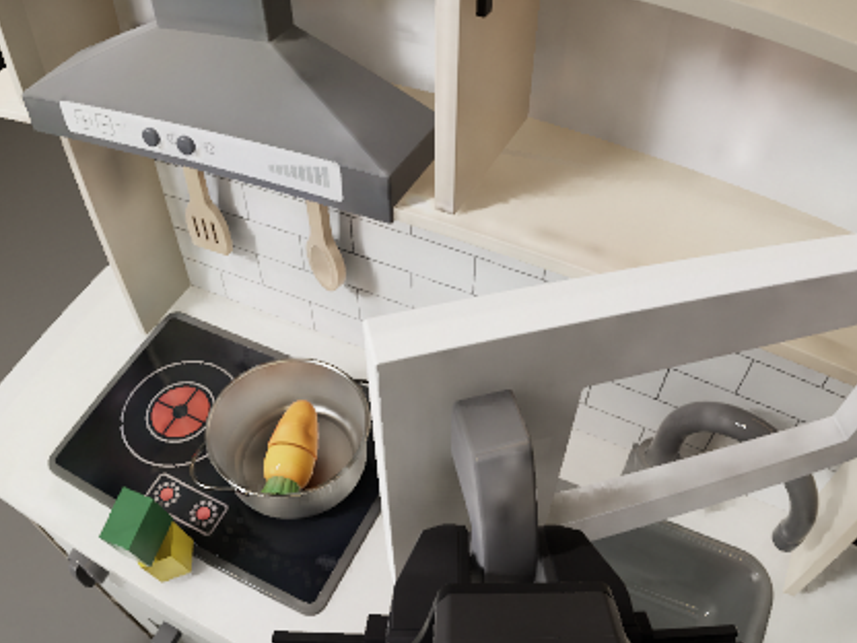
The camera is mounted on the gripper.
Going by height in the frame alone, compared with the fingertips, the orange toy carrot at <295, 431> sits higher.
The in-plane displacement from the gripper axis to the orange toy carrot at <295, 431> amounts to 13 cm left and 10 cm down.
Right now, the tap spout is 32 cm from the gripper tips.
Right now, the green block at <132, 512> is 34 cm from the gripper tips.
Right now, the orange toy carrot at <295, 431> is 37 cm from the gripper tips.
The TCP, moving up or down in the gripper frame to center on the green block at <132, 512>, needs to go 12 cm down.
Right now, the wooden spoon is 38 cm from the gripper tips.
